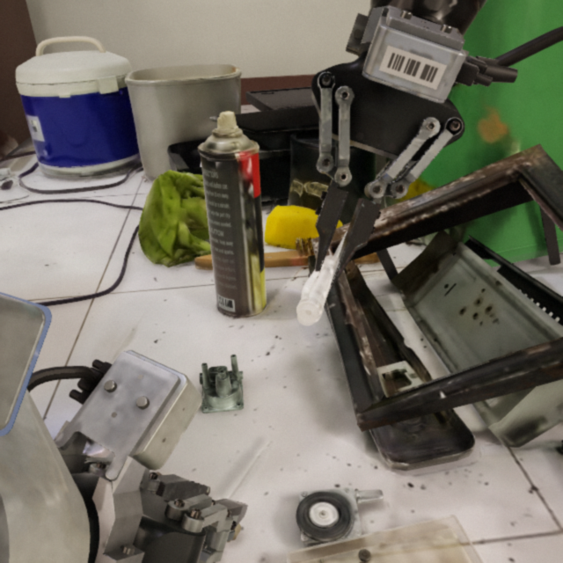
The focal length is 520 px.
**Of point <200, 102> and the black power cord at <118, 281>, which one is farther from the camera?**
point <200, 102>

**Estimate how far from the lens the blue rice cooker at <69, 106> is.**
1060 millimeters

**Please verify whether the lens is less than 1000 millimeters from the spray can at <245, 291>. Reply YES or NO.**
YES

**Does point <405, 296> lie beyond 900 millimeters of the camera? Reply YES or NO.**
NO

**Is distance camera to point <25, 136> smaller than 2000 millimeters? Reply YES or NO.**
YES

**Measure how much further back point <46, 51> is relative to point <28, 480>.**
1527 millimeters

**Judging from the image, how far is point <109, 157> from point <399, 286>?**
763 millimeters

